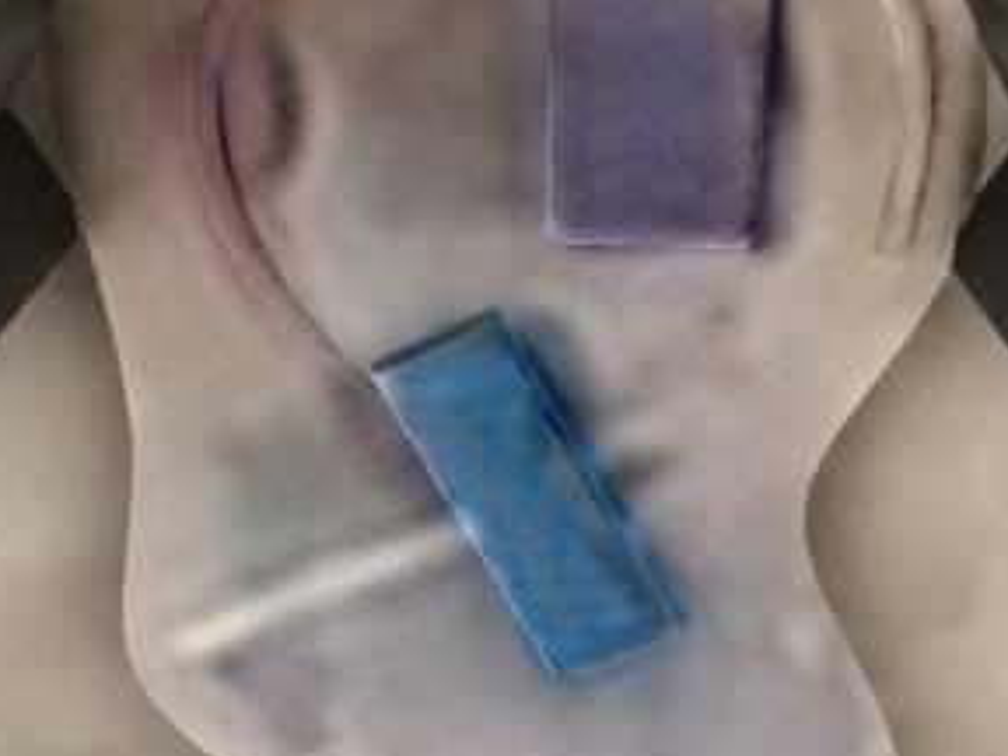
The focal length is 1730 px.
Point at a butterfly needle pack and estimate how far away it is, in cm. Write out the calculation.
Pixel: (439, 313)
Opposite edges: (98, 276), (881, 371)
Apparent span = sqrt((881 - 98)^2 + (371 - 276)^2) = 789 px
True span ≈ 5.7 cm
Distance = focal length * true span / apparent span = 1730 * 5.7 / 789 = 12.5 cm
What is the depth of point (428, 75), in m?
0.118
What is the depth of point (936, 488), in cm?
14.8
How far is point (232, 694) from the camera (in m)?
0.136
